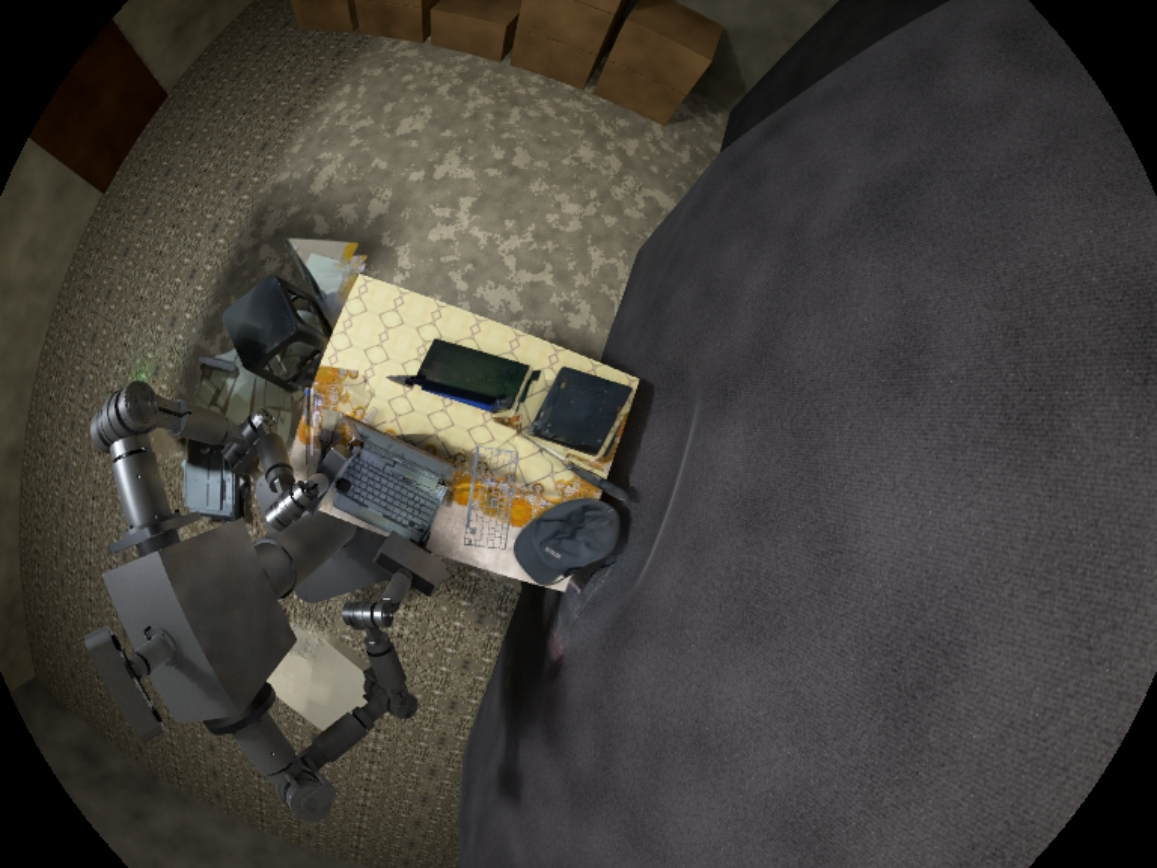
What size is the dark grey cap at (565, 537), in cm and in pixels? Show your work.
Real size: about 29.4 cm
Edges: (519, 563), (617, 510)
Size in the image = sqrt((617 - 519)^2 + (563 - 510)^2) = 111 px
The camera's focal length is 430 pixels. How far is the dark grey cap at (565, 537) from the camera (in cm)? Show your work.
Distance from the camera = focal length * real size / size in the image = 430 * 29.4 / 111 = 113.9 cm
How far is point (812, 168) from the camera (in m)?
0.753
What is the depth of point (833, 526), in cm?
49.7
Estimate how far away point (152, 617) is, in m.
0.384
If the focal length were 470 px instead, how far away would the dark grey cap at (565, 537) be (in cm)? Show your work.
Distance from the camera = focal length * real size / size in the image = 470 * 29.4 / 111 = 124.5 cm
